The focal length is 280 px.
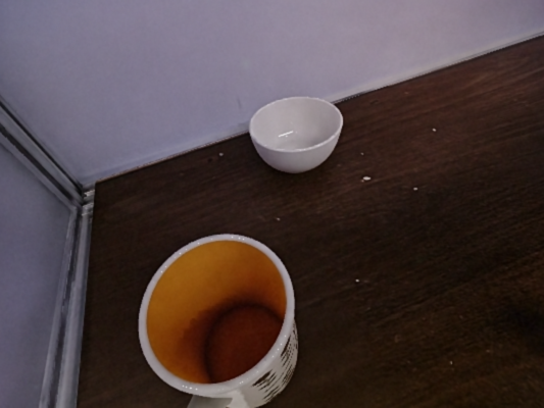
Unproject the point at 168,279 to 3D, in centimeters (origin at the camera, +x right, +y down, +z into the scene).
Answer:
(-6.8, 5.0, 17.5)

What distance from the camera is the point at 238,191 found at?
37.0cm

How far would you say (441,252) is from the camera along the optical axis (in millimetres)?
290

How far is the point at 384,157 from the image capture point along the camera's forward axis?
15.12 inches

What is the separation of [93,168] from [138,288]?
0.870ft

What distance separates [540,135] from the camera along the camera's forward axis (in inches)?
15.06

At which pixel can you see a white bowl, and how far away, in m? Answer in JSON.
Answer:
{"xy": [290, 133], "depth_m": 0.411}

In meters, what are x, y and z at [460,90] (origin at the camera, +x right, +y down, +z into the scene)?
(0.298, -0.181, 0.465)

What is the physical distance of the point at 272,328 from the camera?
0.808ft

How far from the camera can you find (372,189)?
351 mm

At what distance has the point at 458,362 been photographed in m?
0.229

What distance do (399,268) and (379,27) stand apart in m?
0.396

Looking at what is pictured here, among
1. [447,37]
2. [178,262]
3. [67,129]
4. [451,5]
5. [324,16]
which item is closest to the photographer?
[178,262]

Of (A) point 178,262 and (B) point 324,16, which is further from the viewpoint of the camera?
(B) point 324,16

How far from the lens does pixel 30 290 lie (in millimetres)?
312

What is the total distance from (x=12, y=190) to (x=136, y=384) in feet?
0.995

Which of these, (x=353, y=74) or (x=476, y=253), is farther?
(x=353, y=74)

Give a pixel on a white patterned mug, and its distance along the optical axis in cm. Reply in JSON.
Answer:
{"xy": [214, 307], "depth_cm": 24.5}

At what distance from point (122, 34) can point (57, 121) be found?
0.521 ft
